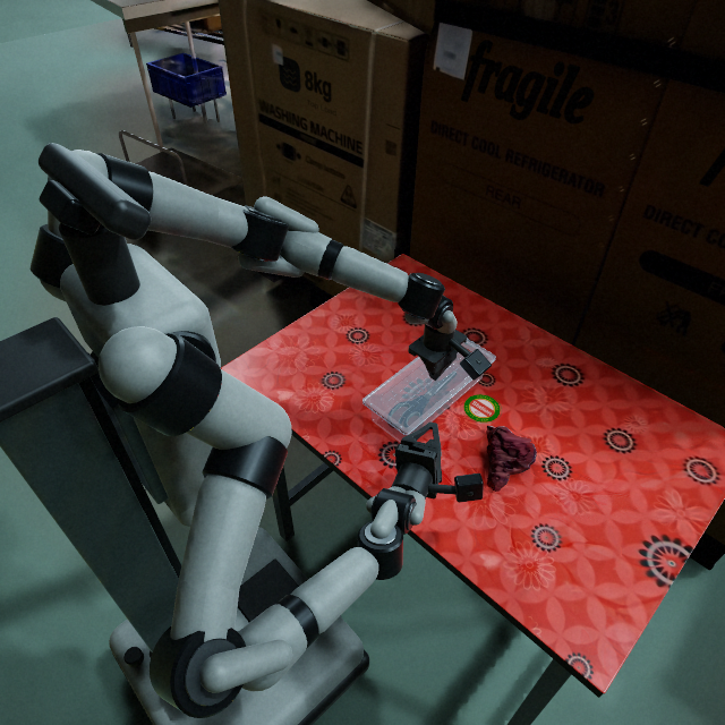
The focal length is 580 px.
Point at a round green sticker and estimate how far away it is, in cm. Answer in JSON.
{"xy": [478, 407], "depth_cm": 119.9}
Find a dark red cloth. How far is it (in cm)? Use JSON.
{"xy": [518, 454], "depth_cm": 107.4}
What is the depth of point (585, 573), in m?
0.948
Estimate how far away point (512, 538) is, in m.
0.991
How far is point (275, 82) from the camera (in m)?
1.972
